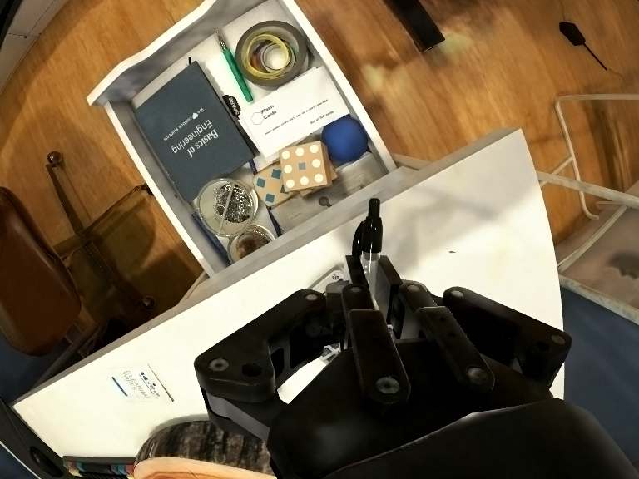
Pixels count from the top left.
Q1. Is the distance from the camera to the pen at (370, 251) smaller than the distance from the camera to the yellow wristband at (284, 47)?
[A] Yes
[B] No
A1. [A]

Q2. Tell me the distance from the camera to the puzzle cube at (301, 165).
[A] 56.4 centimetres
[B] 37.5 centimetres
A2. [B]

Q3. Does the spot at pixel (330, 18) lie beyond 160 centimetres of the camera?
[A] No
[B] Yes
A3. [A]

